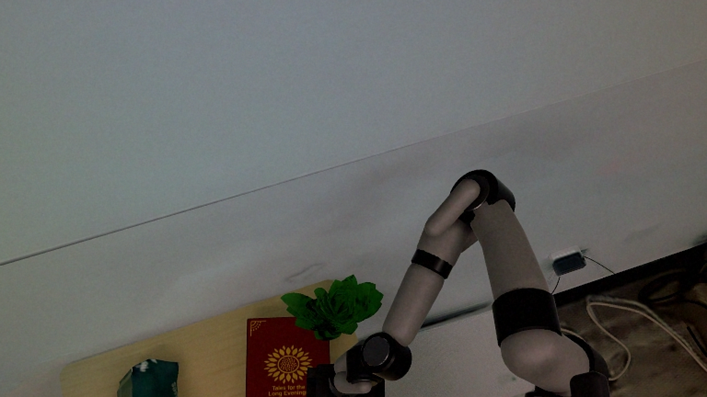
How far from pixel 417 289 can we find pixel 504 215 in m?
0.176

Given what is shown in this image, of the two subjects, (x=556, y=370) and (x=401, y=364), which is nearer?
(x=556, y=370)

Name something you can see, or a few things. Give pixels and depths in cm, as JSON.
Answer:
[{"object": "green leafy plant", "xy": [346, 302], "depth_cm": 160.3}]

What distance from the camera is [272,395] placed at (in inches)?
63.04

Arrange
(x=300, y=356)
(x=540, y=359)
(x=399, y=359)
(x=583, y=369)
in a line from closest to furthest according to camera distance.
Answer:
(x=540, y=359)
(x=583, y=369)
(x=399, y=359)
(x=300, y=356)

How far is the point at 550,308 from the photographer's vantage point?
109.4 centimetres

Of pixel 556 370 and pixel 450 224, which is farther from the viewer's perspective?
pixel 450 224

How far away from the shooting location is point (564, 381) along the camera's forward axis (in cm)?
111.1

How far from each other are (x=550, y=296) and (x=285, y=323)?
0.710m

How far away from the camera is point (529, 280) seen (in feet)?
3.654

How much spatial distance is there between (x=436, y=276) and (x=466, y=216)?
0.339 ft

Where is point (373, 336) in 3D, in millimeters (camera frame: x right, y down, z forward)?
(31, 214, 1238)

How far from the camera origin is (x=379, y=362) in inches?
47.55

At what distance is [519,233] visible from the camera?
1175 millimetres

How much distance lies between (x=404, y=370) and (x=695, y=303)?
1.520 meters

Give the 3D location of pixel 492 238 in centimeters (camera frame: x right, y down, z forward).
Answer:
(20.4, 5.9, 117.6)

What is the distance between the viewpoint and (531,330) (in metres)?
1.070

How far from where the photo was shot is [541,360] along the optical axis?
1.056 m
